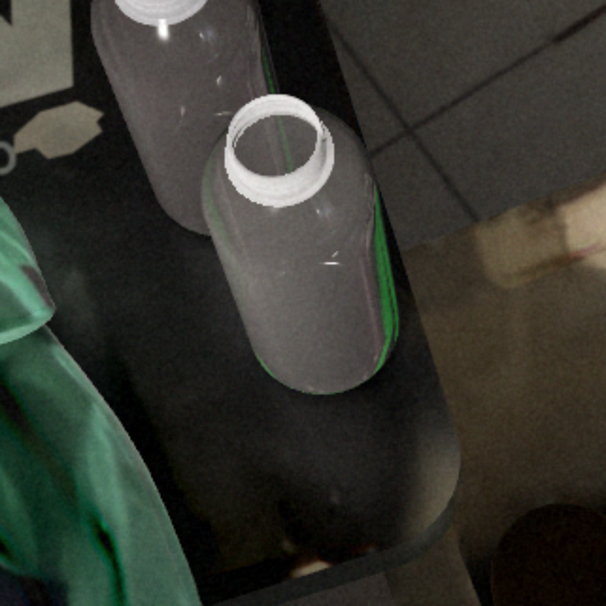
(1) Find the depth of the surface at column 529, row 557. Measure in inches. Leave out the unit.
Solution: 57.2
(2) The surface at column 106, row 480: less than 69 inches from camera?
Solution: Yes.
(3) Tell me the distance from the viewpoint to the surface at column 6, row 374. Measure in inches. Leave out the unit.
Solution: 29.3
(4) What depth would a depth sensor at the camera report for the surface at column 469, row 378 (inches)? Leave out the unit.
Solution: 49.7
